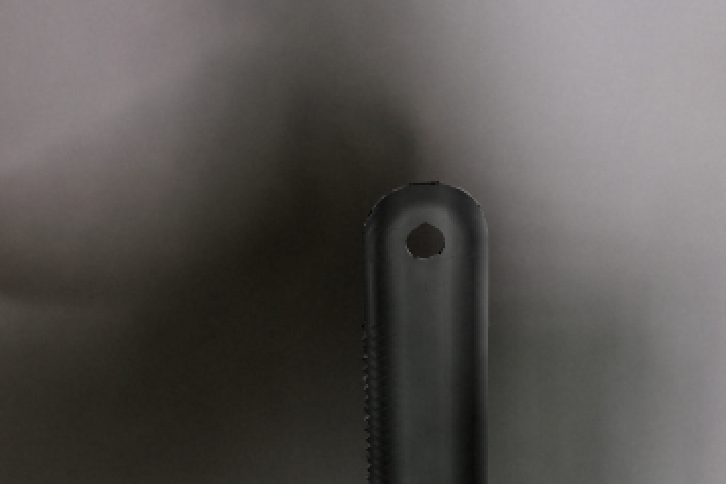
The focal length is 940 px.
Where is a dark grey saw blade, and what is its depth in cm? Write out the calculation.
Pixel: (444, 468)
Opposite edges: (368, 435), (487, 435)
Size in the image = 487 - 368 = 119 px
Physical size ≈ 1.1 cm
Depth = focal length * physical size / size in the image = 940 * 1.1 / 119 = 8.7 cm
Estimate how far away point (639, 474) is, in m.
0.138
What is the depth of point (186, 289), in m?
0.129
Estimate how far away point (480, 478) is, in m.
0.090
